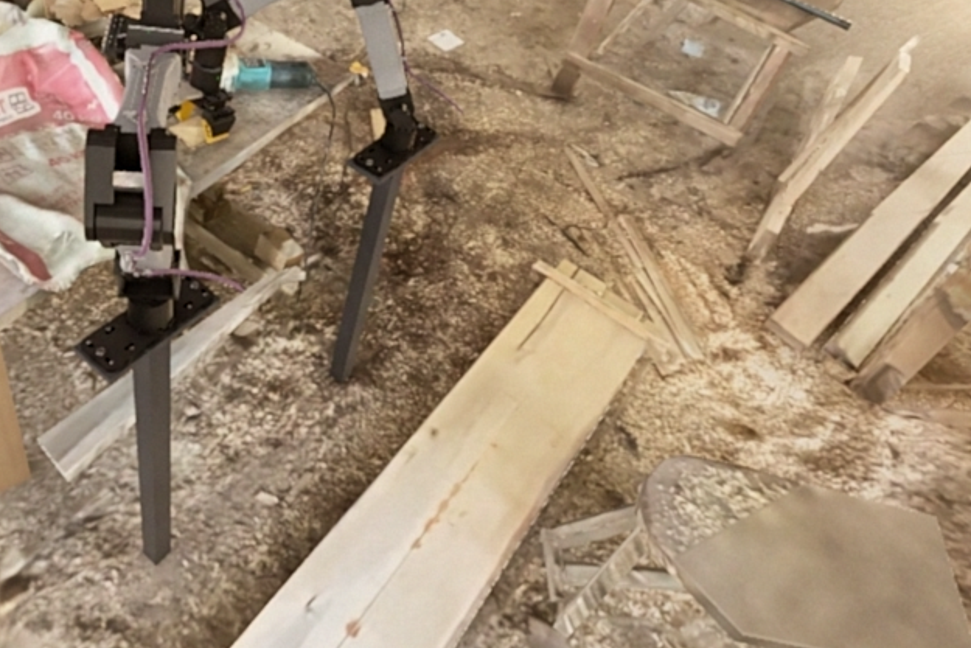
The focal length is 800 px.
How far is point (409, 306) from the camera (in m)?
2.320
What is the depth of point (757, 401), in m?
2.363
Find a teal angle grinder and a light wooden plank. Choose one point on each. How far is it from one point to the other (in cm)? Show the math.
Teal angle grinder: pixel (252, 73), depth ≈ 162.7 cm
Light wooden plank: pixel (414, 519), depth ≈ 180.4 cm
Offset in the image plane ≈ 103.7 cm
Depth offset = 180.4 − 162.7 = 17.7 cm
Total distance = √(offset in the image plane² + depth offset²) = √(103.7² + 17.7²) = 105.2 cm
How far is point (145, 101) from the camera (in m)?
0.859
